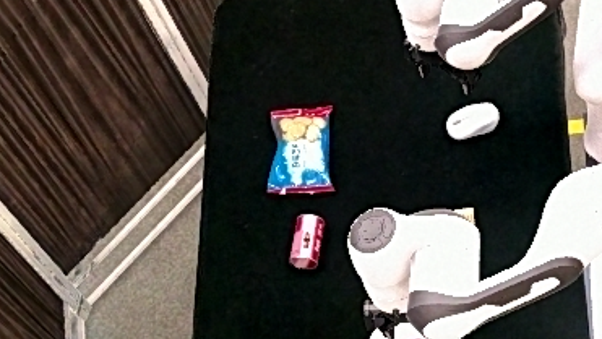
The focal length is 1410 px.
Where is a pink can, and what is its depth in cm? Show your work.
Pixel: (309, 231)
Edge pixels: (302, 268), (311, 214)
Size in pixels = √((311 - 302)² + (268 - 214)²) = 55 px
Physical size ≈ 10.3 cm
Distance from the camera = focal length × physical size / size in pixels = 1410 × 10.3 / 55 = 264.1 cm
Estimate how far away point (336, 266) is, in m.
2.636
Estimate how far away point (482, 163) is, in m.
2.717
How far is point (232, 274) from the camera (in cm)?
265.5
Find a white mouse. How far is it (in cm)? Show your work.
Pixel: (481, 122)
Edge pixels: (446, 127), (498, 113)
Size in pixels = √((498 - 446)² + (127 - 113)²) = 54 px
Physical size ≈ 10.5 cm
Distance from the camera = focal length × physical size / size in pixels = 1410 × 10.5 / 54 = 274.2 cm
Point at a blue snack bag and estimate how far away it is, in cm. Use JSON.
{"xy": [294, 146], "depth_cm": 274.1}
